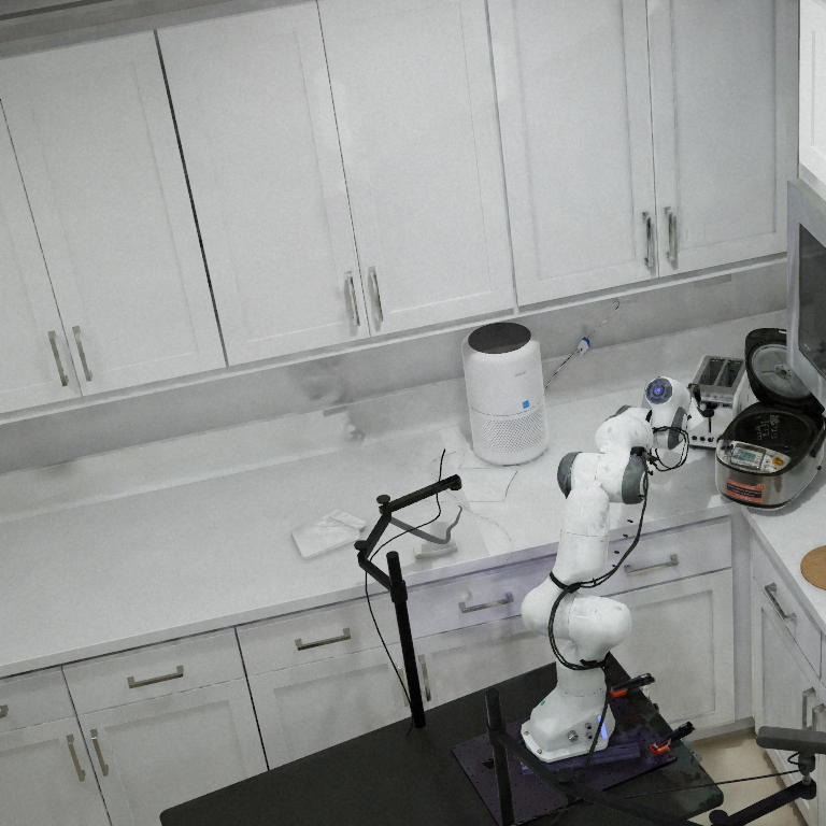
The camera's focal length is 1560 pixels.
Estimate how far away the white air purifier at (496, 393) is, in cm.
430.0
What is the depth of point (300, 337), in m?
4.05
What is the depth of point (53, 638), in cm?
404.0
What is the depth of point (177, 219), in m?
3.82
